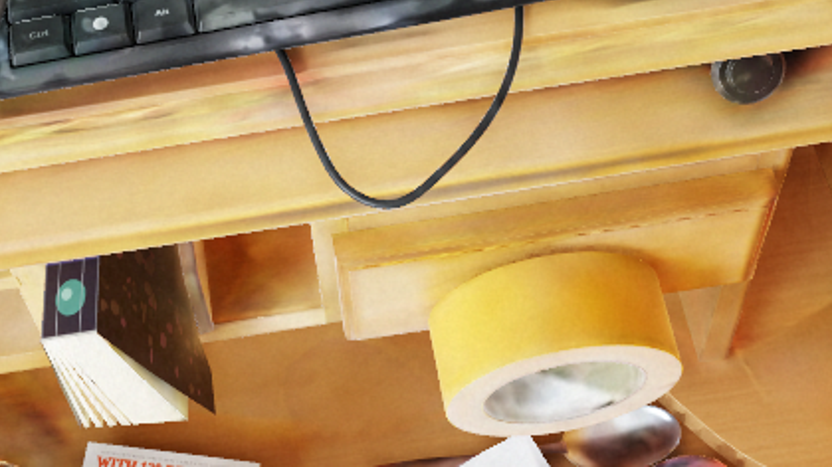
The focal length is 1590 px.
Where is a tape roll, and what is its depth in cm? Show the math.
Position in the image: (496, 341)
Endpoints: (438, 366), (669, 320)
Size in the image = √((669 - 438)² + (366 - 320)²) = 236 px
Actual size ≈ 11.3 cm
Depth = focal length × actual size / size in the image = 1590 × 11.3 / 236 = 76.1 cm
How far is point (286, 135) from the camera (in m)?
0.628
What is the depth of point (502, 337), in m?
0.747
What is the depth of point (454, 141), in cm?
62.4
